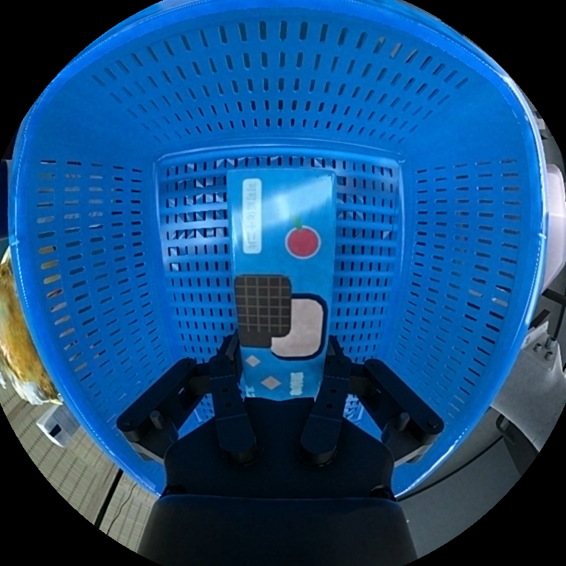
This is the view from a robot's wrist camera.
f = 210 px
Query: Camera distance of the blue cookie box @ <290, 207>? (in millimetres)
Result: 92 millimeters
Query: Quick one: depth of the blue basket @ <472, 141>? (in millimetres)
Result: 67 millimeters
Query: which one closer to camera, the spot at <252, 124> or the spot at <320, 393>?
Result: The spot at <320, 393>
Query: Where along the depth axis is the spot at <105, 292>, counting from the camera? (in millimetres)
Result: 99 millimeters
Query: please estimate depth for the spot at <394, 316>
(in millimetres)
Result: 158 millimeters
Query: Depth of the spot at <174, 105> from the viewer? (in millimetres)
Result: 75 millimeters
